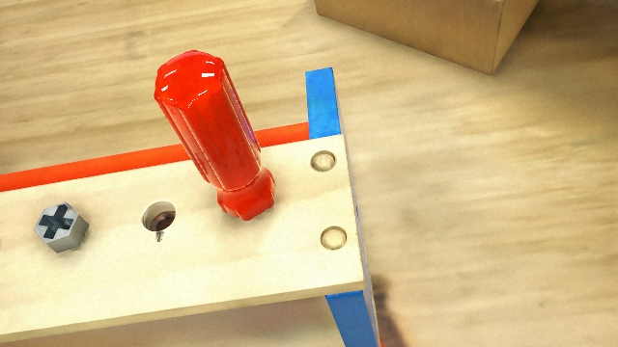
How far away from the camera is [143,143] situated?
44.4 cm

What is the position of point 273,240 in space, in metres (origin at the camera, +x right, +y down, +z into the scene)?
(-0.014, 0.027, 0.252)

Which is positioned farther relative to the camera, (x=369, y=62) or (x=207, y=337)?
(x=369, y=62)

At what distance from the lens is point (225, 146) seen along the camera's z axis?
0.706 ft

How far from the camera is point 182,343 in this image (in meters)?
0.282

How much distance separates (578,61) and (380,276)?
203 mm

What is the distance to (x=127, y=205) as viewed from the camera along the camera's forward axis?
27.3 centimetres

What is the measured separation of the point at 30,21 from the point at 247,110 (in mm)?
233

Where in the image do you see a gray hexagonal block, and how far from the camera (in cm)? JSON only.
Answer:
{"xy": [64, 229], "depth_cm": 25.8}

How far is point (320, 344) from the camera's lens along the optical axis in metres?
0.300

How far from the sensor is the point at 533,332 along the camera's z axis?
13.07 inches

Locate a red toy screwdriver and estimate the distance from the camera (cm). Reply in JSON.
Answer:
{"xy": [204, 127], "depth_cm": 20.3}

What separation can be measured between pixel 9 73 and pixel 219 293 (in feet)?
1.177

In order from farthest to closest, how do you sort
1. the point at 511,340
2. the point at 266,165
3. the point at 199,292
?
1. the point at 511,340
2. the point at 266,165
3. the point at 199,292

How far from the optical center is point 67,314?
25.0 cm

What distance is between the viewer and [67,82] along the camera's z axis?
489 mm

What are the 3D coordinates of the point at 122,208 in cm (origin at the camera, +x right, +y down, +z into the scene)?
(-8.2, 1.5, 27.2)

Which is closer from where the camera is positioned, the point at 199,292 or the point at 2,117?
the point at 199,292

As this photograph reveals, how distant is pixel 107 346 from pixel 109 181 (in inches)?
2.89
